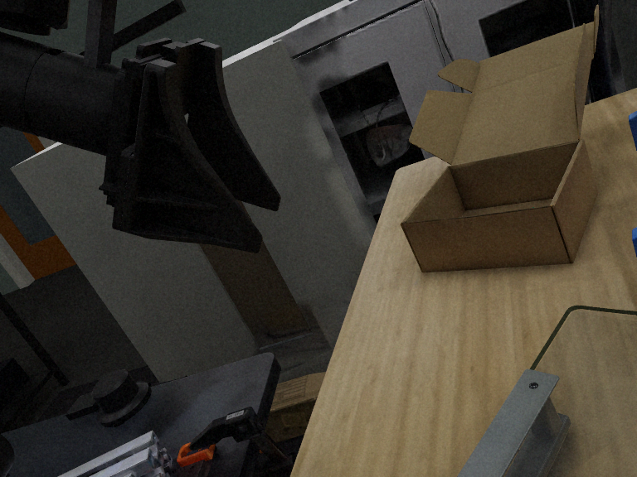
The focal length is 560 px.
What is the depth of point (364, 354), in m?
0.580
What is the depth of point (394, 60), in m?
1.369
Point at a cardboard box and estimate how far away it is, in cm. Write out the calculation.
Location: (527, 159)
Opposite edges: (409, 138), (579, 138)
Size in pixels = 579 - 409 = 170 px
Real size ≈ 21.5 cm
Distance from the camera = focal length * real size / size in pixels = 560 * 21.5 / 170 = 70.8 cm
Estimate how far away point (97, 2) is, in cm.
32.1
